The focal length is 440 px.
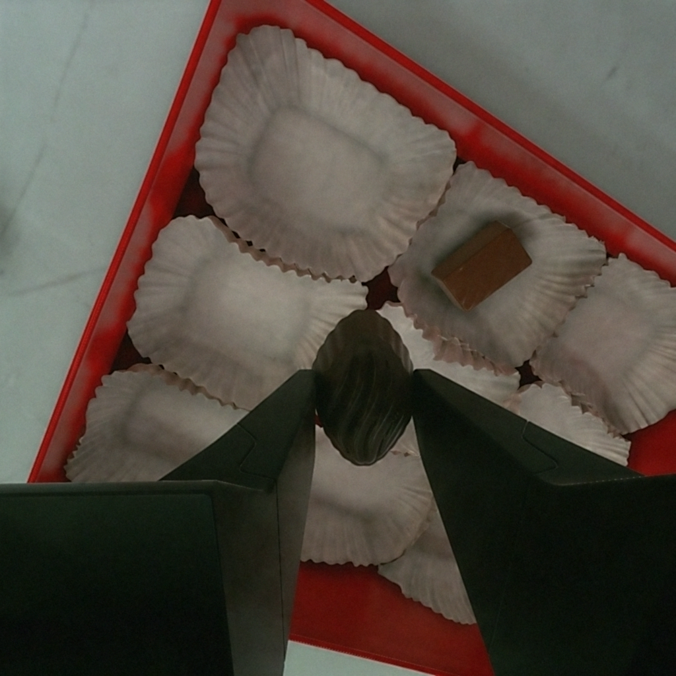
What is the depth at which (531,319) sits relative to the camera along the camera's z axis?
0.203 metres

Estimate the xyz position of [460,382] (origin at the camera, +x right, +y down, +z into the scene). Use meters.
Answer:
(0.061, 0.022, 0.217)

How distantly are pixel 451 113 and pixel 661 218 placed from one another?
0.436 feet

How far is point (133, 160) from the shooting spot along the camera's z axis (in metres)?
0.169

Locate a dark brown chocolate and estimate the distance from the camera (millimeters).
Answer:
(368, 387), 96 millimeters

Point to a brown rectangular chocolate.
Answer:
[492,255]

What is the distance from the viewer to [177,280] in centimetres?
17.9

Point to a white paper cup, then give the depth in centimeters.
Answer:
(357, 197), 18.1 centimeters

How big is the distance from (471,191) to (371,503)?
16.4 cm

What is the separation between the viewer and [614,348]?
22.1cm

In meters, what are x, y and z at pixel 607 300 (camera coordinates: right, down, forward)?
(0.130, -0.018, 0.212)

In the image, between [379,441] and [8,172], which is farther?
[8,172]

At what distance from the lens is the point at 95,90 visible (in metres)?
0.160

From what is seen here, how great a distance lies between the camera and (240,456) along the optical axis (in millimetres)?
62

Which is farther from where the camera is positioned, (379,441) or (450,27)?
(450,27)

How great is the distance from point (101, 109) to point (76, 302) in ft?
0.249

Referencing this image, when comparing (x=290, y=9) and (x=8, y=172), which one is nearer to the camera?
(x=290, y=9)

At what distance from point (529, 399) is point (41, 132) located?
24.1 centimetres

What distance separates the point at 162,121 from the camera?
165 millimetres

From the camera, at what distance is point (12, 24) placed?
0.493ft
